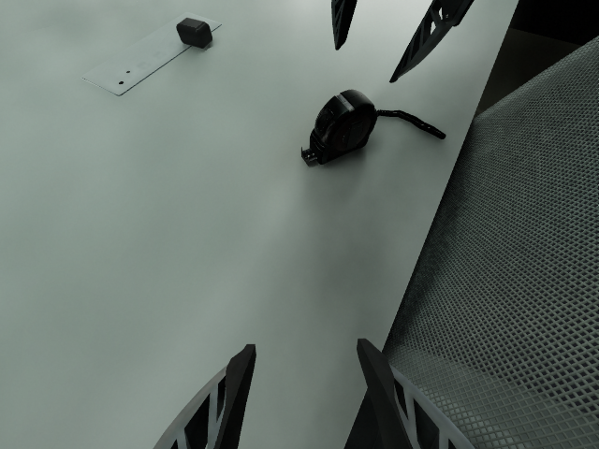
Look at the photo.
**Question:** Need to know if the tape measure at (347, 130) is further from the camera than the spot at (415, 93).
**Answer:** no

**Question:** Find the distance between the spot at (7, 337) and the camera. Report lengths in mm.
**Answer:** 250mm

**Question:** Depth of the spot at (350, 304) from the viewer? Report lengths in mm.
**Answer:** 263mm

**Question:** Which is closest to the camera between the spot at (243, 336) and the spot at (22, 88)?
**Answer:** the spot at (243, 336)

**Question:** How much further from the camera does the spot at (78, 65) appear to be than the spot at (330, 103)? Report lengths in mm.
**Answer:** 171mm

**Question:** What distance is there between the tape measure at (347, 130) and the spot at (415, 93)? Report lengths in mm.
**Answer:** 223mm

**Question:** How far do you reckon the spot at (243, 336) is from the spot at (22, 88)? Report lengths in mm.
**Answer:** 626mm

